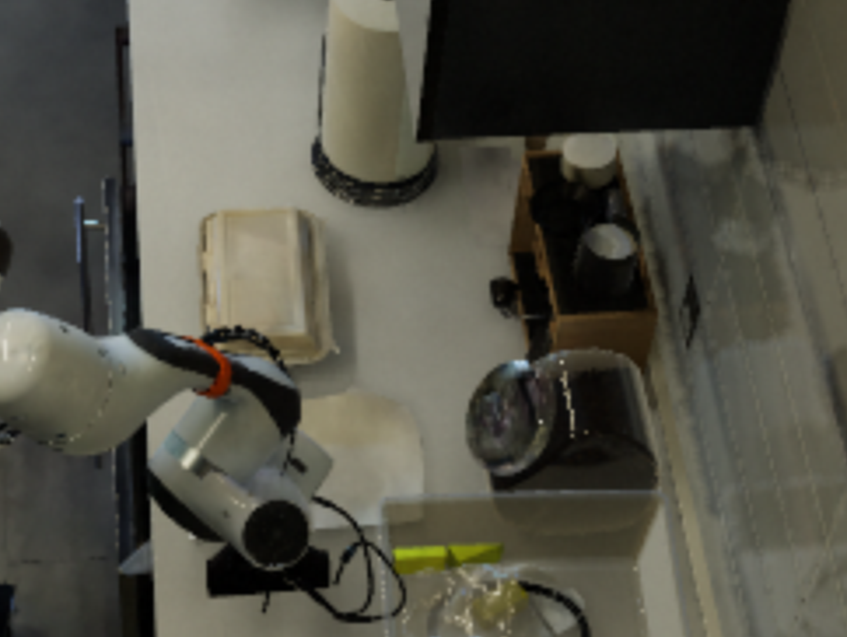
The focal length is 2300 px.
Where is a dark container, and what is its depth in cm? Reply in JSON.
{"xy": [610, 446], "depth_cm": 253.1}
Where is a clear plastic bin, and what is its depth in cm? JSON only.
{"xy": [638, 572], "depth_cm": 263.2}
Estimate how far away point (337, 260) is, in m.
2.91
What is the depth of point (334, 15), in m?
2.77
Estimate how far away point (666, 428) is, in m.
2.64
